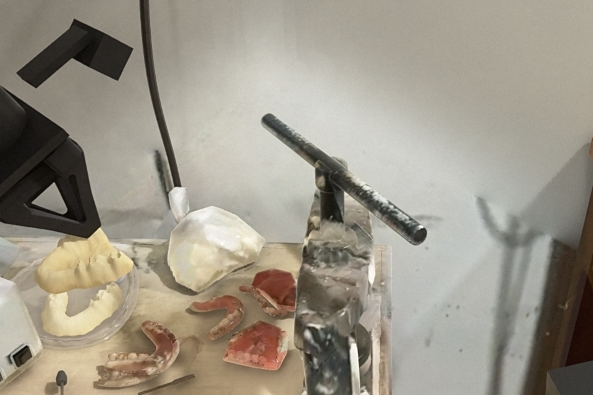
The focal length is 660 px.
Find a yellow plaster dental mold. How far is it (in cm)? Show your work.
Location: (102, 261)
Edge pixels: (36, 268), (122, 252)
Size in the image = √((122 - 36)² + (268 - 252)²) = 87 px
Actual size ≈ 6.1 cm
Depth = focal length × actual size / size in the image = 660 × 6.1 / 87 = 46.3 cm
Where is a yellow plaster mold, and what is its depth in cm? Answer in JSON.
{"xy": [76, 327], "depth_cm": 57.2}
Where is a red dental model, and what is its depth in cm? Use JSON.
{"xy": [274, 279], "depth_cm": 60.9}
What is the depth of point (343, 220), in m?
0.455
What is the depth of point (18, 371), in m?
0.532
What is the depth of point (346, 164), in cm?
43.3
